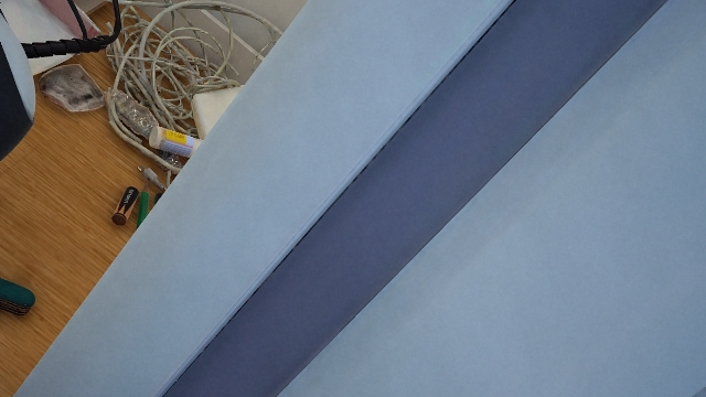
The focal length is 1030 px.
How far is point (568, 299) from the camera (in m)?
0.42
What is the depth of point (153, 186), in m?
1.07
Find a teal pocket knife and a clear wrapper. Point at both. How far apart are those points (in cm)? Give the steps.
Teal pocket knife: pixel (19, 302), depth ~ 84.1 cm
Clear wrapper: pixel (142, 127), depth ~ 109.1 cm
Gap across the image ~ 16.8 cm
Depth gap = 109.1 - 84.1 = 25.0 cm
Distance = sqrt(gap across the image**2 + depth gap**2) = sqrt(16.8**2 + 25.0**2) = 30.1 cm
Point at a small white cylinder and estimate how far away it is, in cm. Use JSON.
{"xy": [170, 145], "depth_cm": 108.3}
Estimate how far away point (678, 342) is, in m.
0.40
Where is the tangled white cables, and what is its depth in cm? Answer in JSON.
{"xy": [171, 7], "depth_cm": 114.0}
